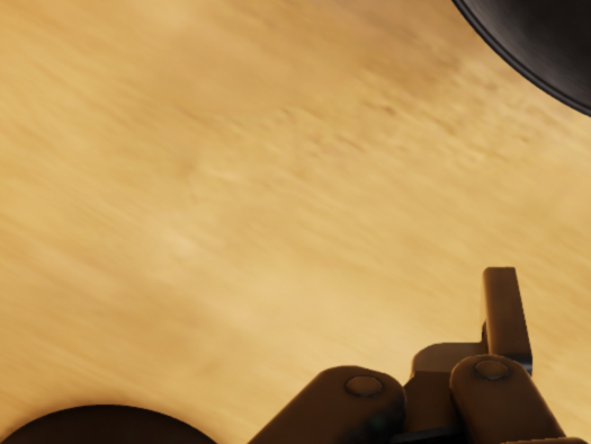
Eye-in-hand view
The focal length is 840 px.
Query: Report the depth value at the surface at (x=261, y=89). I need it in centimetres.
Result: 31.2 cm
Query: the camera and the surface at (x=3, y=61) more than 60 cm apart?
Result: no
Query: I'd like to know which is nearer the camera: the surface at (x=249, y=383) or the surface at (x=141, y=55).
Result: the surface at (x=141, y=55)
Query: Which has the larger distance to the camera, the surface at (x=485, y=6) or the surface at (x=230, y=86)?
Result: the surface at (x=230, y=86)
